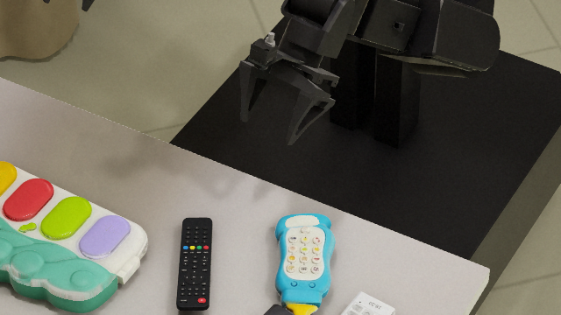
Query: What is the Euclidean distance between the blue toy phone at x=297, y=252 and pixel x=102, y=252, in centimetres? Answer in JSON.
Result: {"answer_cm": 25}
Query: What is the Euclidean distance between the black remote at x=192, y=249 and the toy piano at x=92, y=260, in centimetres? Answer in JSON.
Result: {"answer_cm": 13}
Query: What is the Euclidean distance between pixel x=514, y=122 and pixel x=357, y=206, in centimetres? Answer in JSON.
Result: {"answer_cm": 37}
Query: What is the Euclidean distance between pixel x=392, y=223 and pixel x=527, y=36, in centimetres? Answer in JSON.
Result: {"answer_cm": 89}
